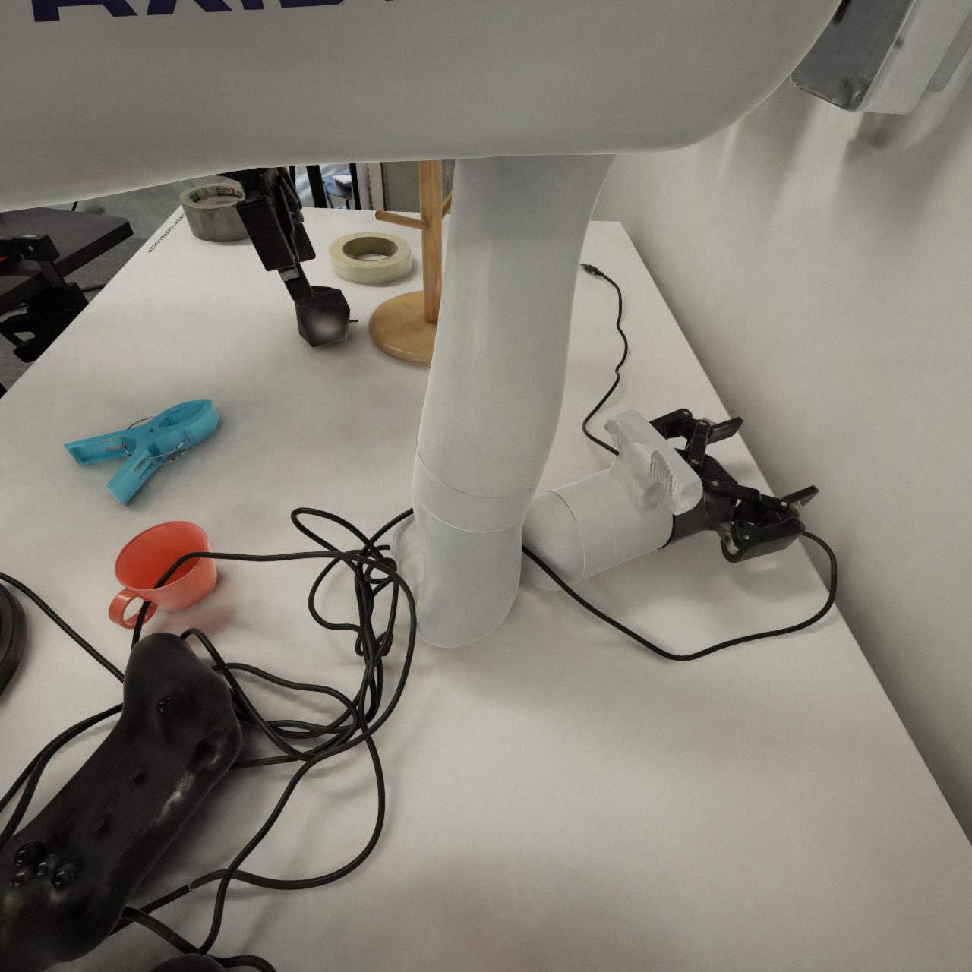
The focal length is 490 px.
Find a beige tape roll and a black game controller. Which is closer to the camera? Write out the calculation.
Beige tape roll: pixel (367, 275), depth: about 68.2 cm
Black game controller: pixel (149, 796), depth: about 24.9 cm
Comparison: 24.9 < 68.2
Closer to the camera: black game controller
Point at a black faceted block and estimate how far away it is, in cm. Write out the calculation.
Pixel: (331, 322)
Opposite edges: (318, 286), (332, 342)
Apparent span = sqrt((332 - 318)^2 + (342 - 286)^2) = 58 px
Actual span: about 6.7 cm
Distance = focal length * actual span / apparent span = 490 * 6.7 / 58 = 56.6 cm
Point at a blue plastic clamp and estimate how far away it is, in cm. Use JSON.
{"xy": [203, 415], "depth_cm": 46.6}
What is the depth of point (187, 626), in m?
0.35
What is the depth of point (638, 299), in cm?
71.3
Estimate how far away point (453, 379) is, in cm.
22.2
